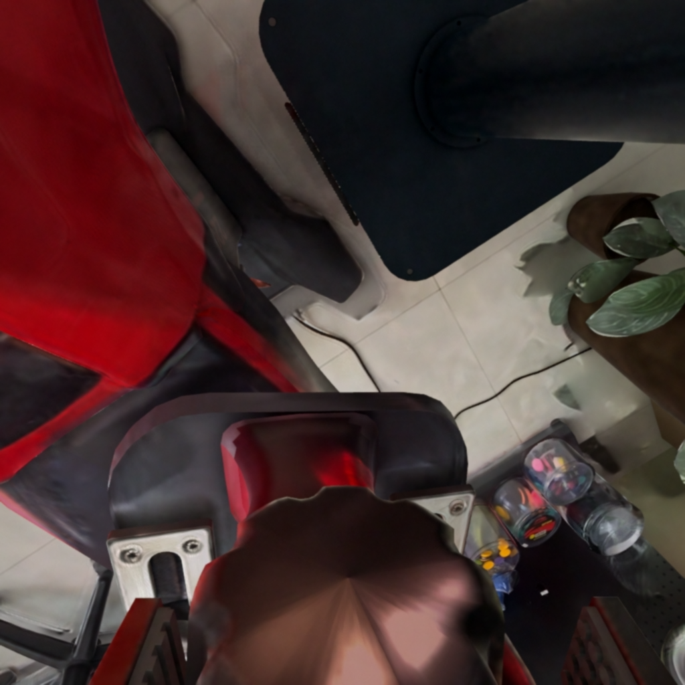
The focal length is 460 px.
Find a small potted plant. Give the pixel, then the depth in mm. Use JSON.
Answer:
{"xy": [659, 228], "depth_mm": 938}

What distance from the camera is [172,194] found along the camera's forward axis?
0.285 m

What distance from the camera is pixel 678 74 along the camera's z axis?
0.319m

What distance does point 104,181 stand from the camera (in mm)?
225

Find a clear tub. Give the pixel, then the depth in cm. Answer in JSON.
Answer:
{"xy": [611, 523], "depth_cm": 130.8}

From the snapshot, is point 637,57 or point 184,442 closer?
point 184,442

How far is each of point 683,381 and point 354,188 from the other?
2.491 feet

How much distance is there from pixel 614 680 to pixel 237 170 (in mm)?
988

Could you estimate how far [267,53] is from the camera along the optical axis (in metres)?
0.686

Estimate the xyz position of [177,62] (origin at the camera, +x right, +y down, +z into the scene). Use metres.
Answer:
(-0.311, -0.529, 0.863)

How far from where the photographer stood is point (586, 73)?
0.398 meters

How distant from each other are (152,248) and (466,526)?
0.235 meters

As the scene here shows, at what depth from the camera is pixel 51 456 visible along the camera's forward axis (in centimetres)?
27.2

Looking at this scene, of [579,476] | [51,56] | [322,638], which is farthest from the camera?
[579,476]

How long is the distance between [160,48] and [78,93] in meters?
0.769

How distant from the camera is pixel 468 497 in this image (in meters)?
0.258

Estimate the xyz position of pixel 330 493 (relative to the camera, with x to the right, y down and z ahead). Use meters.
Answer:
(-0.002, 0.032, 0.098)

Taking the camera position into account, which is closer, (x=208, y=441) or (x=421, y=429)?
(x=208, y=441)

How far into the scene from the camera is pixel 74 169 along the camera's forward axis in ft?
0.661
